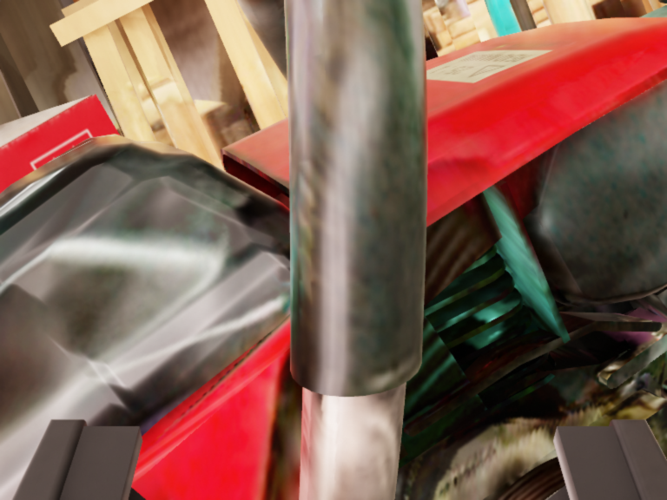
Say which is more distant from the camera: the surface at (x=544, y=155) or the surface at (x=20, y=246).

Measured from the camera, the farther of the surface at (x=544, y=155) and the surface at (x=20, y=246) is the surface at (x=544, y=155).

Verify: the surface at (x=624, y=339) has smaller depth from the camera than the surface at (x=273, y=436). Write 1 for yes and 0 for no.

0

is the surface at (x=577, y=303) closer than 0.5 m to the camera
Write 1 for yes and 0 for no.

1

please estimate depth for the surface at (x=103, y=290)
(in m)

From the look of it, the surface at (x=103, y=290) is 0.169 m from the camera.

